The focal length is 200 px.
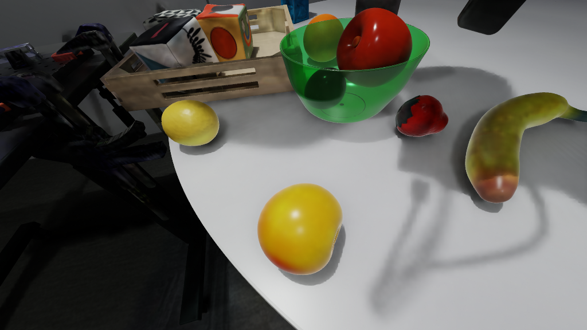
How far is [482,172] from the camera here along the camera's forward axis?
15.7 cm

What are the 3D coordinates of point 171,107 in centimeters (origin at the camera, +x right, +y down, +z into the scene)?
(-13.1, -6.2, 20.9)

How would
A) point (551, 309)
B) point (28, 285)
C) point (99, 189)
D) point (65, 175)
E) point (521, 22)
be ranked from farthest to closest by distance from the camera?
1. point (65, 175)
2. point (99, 189)
3. point (28, 285)
4. point (521, 22)
5. point (551, 309)

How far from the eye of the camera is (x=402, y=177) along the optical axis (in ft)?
0.624

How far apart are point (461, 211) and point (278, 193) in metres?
0.156

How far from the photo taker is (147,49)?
265 mm

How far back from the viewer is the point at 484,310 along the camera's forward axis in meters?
0.122

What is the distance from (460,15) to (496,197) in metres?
0.130

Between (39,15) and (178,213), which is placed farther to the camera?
(39,15)

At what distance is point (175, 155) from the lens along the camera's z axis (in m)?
0.236

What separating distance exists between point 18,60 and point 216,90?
15.91 inches

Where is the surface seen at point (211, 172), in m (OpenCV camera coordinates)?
(-0.090, 0.008, 0.214)

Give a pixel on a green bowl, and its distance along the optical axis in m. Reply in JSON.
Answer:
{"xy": [348, 103], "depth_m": 0.193}

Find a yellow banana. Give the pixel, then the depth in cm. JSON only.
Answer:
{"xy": [500, 130], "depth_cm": 17.1}

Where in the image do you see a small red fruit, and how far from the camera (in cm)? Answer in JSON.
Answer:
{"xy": [414, 112], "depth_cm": 19.5}

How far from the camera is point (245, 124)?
26.5 centimetres

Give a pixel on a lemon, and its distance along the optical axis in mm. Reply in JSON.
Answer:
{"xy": [200, 124], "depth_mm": 209}

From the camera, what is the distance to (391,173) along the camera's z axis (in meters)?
0.194

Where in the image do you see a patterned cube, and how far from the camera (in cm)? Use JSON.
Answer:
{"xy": [179, 38], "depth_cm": 26.3}

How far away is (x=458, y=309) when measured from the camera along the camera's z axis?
0.405ft

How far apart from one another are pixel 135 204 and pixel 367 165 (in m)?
0.646

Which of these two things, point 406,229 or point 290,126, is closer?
point 406,229

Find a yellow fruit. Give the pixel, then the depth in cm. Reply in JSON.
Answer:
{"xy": [293, 219], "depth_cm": 11.2}
